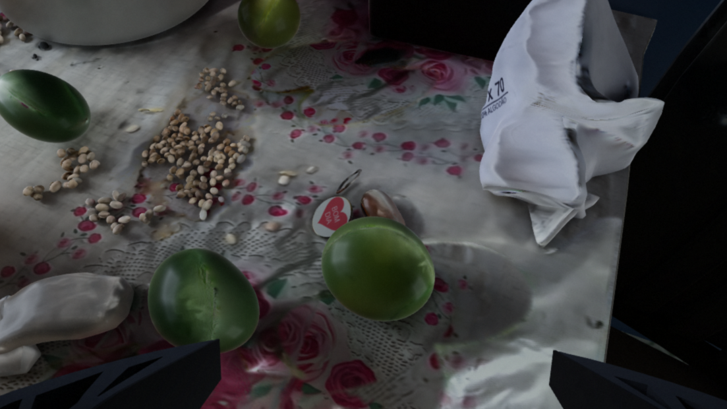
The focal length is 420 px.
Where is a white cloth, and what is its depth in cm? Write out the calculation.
Pixel: (593, 116)
Opposite edges: (502, 42), (624, 168)
Span in pixels = √((624 − 502)² + (168 − 42)²) = 175 px
Real span ≈ 16.3 cm
Depth = focal length × real span / span in pixels = 420 × 16.3 / 175 = 39.1 cm
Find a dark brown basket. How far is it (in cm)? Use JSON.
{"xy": [392, 7], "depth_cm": 45.7}
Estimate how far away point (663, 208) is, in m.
0.52
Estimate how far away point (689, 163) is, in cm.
46.1
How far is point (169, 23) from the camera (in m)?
0.47
